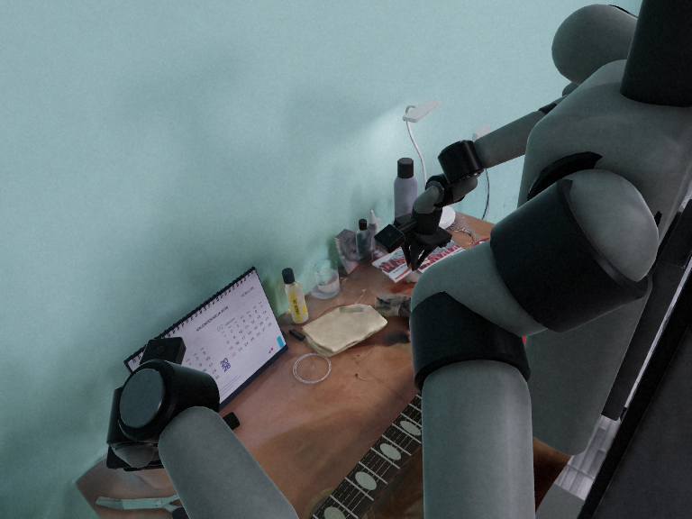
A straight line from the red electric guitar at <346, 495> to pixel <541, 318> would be 395 mm long.
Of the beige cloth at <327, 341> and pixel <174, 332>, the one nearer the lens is pixel <174, 332>.
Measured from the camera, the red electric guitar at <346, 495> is 605 mm away.
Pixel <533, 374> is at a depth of 539 mm.
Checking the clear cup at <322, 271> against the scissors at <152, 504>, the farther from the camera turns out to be the clear cup.
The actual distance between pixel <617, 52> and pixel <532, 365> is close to 343 mm.
